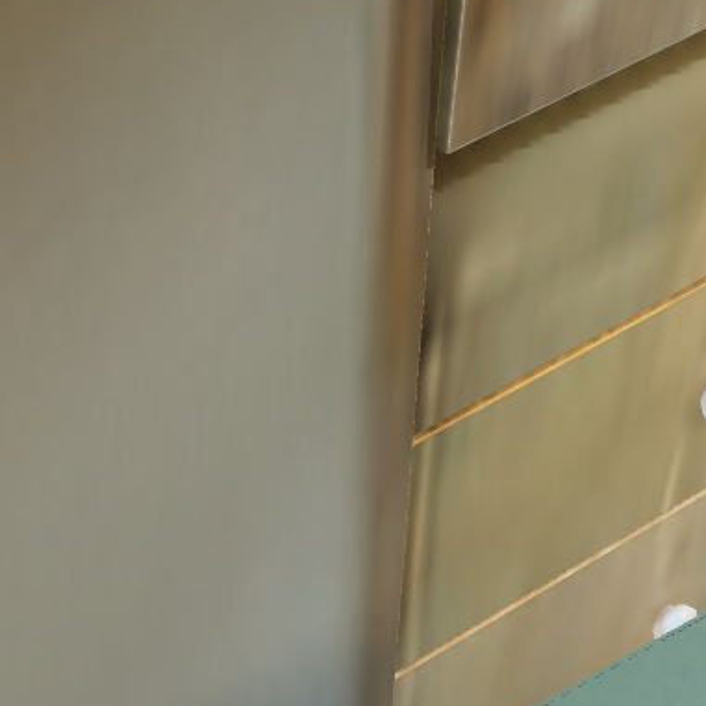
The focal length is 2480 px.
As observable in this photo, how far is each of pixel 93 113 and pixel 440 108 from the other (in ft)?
0.382

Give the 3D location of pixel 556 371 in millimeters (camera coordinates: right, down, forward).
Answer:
(65, 6, 795)

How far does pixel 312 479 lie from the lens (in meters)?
0.725

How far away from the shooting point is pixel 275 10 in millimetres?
578

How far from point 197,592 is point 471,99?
176 mm

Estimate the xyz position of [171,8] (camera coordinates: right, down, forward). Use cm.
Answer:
(-4.1, -7.7, 55.6)

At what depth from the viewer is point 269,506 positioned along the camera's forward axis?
28.37 inches

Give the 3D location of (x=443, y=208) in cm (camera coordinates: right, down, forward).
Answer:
(2.5, -4.1, 69.5)

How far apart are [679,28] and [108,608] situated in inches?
8.97

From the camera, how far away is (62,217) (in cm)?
58.0

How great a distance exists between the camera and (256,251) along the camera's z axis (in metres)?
0.636

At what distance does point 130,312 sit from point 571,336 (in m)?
0.208

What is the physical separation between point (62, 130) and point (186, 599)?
0.675ft

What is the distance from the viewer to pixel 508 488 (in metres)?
0.827

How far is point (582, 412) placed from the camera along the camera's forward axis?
2.705 feet

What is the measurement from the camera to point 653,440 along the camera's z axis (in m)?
0.871

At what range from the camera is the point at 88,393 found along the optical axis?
24.85 inches
